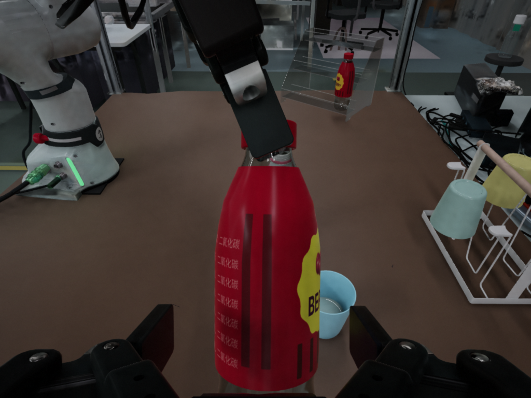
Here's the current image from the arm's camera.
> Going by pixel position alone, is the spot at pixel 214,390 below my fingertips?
Yes.
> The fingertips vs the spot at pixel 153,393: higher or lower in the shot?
In the shot, the fingertips appear higher than the spot at pixel 153,393.
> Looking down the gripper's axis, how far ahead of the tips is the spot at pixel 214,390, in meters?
0.277 m.
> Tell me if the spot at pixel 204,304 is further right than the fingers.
no
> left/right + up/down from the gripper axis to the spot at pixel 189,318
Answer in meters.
Move 0.121 m left and 0.154 m down.
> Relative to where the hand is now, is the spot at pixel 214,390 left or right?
Should be left.
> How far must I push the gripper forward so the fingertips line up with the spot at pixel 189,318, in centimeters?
Close to 36.6 cm.
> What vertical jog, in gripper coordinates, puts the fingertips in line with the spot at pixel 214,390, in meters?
Go 0.217 m down.
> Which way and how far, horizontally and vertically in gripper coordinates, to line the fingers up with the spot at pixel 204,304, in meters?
It's 0.101 m left and 0.140 m down.
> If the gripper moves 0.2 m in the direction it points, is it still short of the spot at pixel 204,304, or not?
yes
